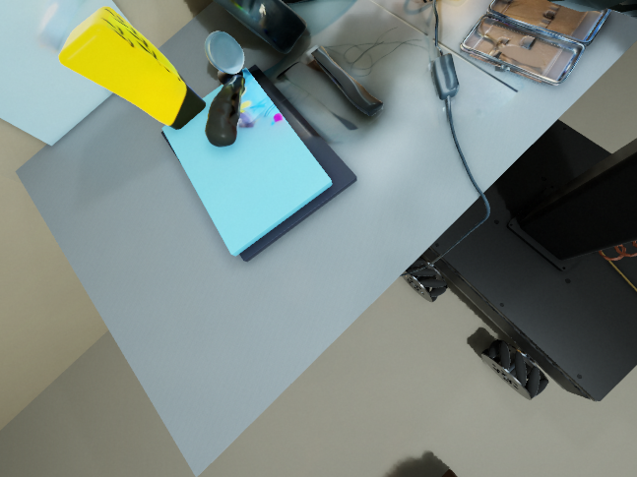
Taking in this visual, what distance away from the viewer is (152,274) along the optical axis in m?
0.501

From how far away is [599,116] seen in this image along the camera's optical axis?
3.982ft

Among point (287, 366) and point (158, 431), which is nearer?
point (287, 366)

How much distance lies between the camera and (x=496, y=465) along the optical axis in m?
1.010

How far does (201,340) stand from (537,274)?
849mm

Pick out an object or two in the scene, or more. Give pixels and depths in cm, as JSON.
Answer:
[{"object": "dark cord switch", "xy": [446, 73], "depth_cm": 49.2}, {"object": "light blue box", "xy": [277, 167], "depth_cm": 48.2}, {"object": "yellow container", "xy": [107, 55], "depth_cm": 39.5}]

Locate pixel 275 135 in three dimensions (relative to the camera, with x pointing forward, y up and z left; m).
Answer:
(0.496, 0.169, 0.072)

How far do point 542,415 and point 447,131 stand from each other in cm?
100.7

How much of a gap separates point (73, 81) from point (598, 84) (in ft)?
5.635

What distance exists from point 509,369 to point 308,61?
0.980 metres

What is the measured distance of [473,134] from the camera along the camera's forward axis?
48.5cm

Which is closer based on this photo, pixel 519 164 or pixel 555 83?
pixel 555 83

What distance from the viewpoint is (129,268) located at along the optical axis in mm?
509

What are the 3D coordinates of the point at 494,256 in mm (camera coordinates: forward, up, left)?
(887, -45, -478)

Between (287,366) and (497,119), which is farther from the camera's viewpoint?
(497,119)

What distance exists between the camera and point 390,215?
1.549 feet

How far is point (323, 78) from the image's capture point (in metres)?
0.546

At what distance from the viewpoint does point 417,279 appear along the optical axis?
1036 mm
